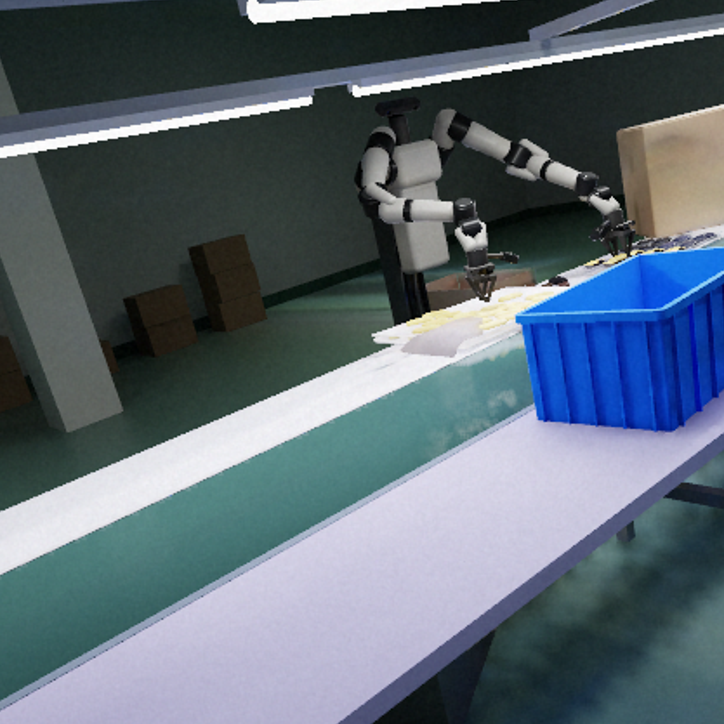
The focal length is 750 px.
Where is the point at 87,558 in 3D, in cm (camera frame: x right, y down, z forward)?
(-44.0, 31.7, 116.1)

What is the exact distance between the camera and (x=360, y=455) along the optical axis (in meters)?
1.333

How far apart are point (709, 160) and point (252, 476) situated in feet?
7.111

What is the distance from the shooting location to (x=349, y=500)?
1.149 m

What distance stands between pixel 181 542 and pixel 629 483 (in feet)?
2.189

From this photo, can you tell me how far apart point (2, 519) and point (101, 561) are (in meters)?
0.420

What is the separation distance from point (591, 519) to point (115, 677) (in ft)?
1.964

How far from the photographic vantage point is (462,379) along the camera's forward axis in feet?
5.418

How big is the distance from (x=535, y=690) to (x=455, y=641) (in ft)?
3.812

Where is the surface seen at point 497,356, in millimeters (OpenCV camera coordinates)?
(316, -4, 1766)

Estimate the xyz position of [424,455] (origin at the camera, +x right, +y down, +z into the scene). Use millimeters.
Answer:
(106, 164, 1263)

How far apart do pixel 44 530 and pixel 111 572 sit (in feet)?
1.007

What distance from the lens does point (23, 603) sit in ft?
3.458

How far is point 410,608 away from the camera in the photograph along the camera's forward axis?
81.6cm

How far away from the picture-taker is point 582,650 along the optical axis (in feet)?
6.074

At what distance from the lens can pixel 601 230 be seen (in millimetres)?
2303

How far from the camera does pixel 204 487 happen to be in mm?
1359

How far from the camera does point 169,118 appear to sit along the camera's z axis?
1.394 m
